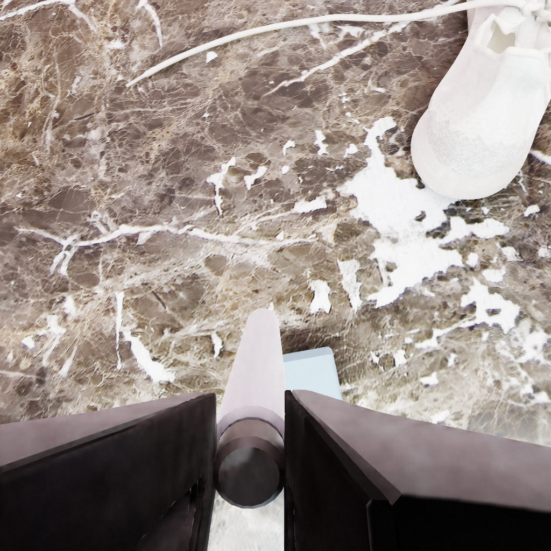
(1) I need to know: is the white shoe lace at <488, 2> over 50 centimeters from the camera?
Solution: No
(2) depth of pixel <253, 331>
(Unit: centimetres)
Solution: 14.8 centimeters
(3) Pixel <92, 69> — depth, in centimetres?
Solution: 35.8 centimeters
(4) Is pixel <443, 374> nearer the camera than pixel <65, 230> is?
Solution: Yes
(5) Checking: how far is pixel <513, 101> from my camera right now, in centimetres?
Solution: 23.4 centimeters
